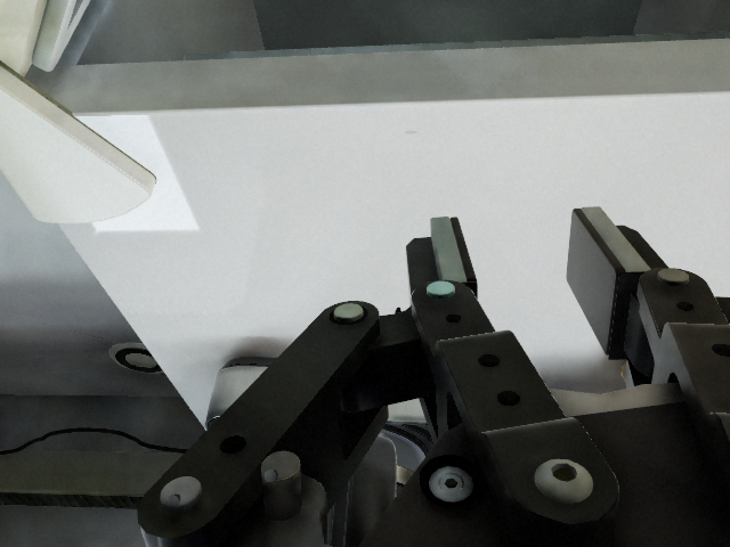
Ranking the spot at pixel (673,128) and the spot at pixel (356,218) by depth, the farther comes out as the spot at pixel (356,218).
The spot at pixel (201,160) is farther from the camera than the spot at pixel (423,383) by 0.209 metres.
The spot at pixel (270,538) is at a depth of 0.087 metres.
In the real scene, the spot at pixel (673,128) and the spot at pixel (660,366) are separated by 0.232 metres, point to point.
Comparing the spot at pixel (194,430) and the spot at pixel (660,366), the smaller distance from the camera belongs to the spot at pixel (660,366).
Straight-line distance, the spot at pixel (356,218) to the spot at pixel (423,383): 0.246 metres.
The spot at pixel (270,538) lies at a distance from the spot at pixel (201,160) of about 0.273 metres.
